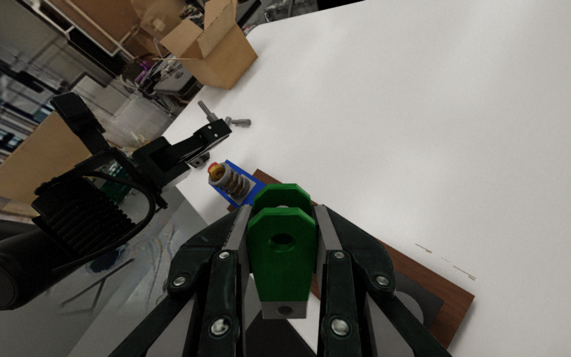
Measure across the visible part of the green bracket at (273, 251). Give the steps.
True span ≈ 3.1 cm
Endpoints: (247, 251), (317, 251)
Apparent span = 317 - 247 = 70 px
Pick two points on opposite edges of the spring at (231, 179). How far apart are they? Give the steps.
True span ≈ 2.9 cm
Endpoints: (222, 191), (237, 172)
Apparent span = √((237 - 222)² + (191 - 172)²) = 24 px
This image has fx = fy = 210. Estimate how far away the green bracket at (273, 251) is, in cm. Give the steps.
Depth = focal length × true span / apparent span = 210 × 3.1 / 70 = 9.3 cm
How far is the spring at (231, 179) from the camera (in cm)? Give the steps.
Depth = focal length × true span / apparent span = 210 × 2.9 / 24 = 25.4 cm
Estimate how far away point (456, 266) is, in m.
0.19
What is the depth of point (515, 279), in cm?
16.7
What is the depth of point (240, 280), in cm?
6.7
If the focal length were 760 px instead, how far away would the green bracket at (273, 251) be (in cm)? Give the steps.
Depth = focal length × true span / apparent span = 760 × 3.1 / 70 = 33.7 cm
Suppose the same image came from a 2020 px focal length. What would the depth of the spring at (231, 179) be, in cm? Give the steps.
Depth = focal length × true span / apparent span = 2020 × 2.9 / 24 = 244.1 cm
